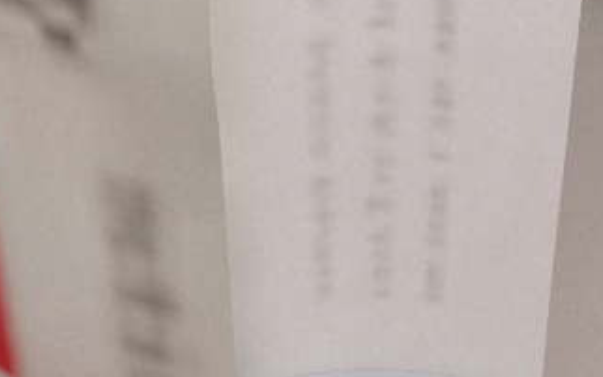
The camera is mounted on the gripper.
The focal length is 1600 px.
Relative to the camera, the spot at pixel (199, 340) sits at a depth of 71 mm.
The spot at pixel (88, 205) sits 68 mm from the camera.
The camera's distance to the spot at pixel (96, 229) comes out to 69 mm.
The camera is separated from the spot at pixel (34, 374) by 79 mm.
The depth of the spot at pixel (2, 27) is 64 mm.
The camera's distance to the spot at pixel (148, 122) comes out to 64 mm.
